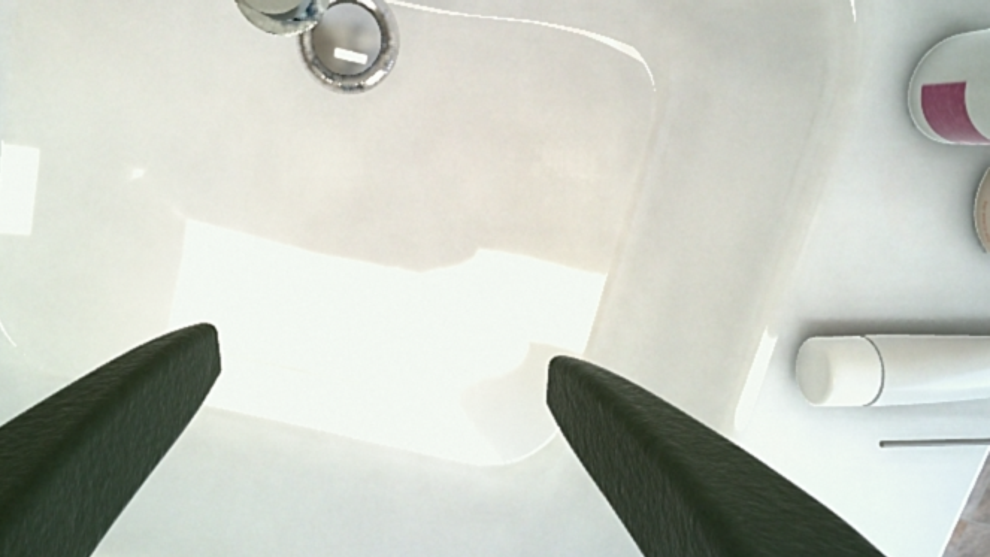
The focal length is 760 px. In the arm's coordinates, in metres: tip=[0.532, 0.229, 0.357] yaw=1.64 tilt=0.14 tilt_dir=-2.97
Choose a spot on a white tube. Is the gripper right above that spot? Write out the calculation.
White tube: at (968, 360)
Going straight down, the gripper lands at: (415, 214)
Error right in the picture ~ 0.211 m
Error up in the picture ~ -0.036 m
Picture right, in the arm's axes = (cos(yaw), sin(yaw)) = (cos(1.64), sin(1.64)) = (-0.069, 0.998)
Picture up, in the arm's axes = (-sin(yaw), cos(yaw)) = (-0.998, -0.069)
Move = error right * picture right + error up * picture up = 0.211 * (-0.069, 0.998) + (-0.036) * (-0.998, -0.069) = (0.021, 0.213) m
Target = tip + move = (0.532, 0.229) + (0.021, 0.213) = (0.553, 0.442) m
Length of the move = sqrt(0.021**2 + 0.213**2) = 0.214 m
Lined up (within 0.02 m)? 0.214 >= 0.02, so no
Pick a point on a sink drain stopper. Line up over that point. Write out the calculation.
Sink drain stopper: at (345, 36)
Going straight down, the gripper lands at: (415, 214)
Error right in the picture ~ -0.038 m
Error up in the picture ~ 0.095 m
Picture right, in the arm's axes = (cos(yaw), sin(yaw)) = (cos(1.64), sin(1.64)) = (-0.069, 0.998)
Picture up, in the arm's axes = (-sin(yaw), cos(yaw)) = (-0.998, -0.069)
Move = error right * picture right + error up * picture up = -0.038 * (-0.069, 0.998) + 0.095 * (-0.998, -0.069) = (-0.092, -0.044) m
Target = tip + move = (0.532, 0.229) + (-0.092, -0.044) = (0.440, 0.185) m
Length of the move = sqrt((-0.092)**2 + (-0.044)**2) = 0.102 m
Lined up before moving (within 0.02 m)? 0.102 >= 0.02, so no
